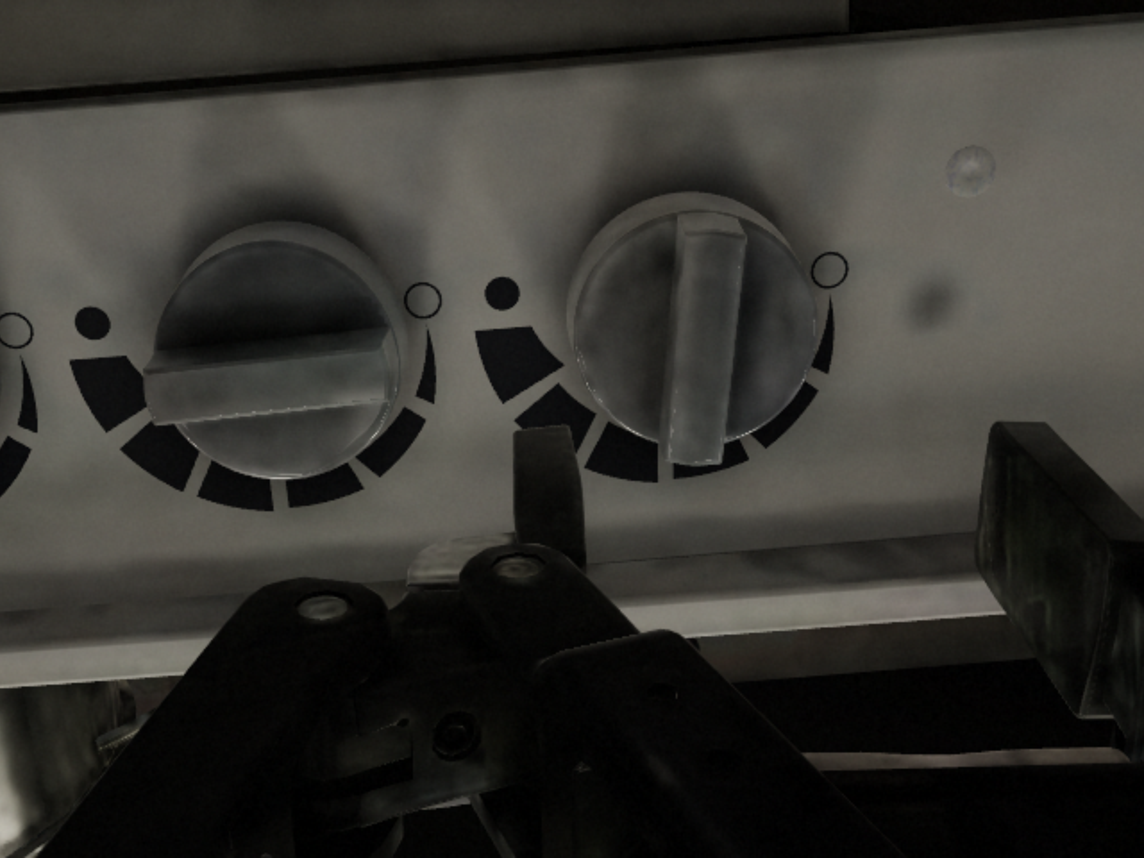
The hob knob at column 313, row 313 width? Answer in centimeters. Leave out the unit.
4.0
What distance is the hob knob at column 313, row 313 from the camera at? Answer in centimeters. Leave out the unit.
20.8
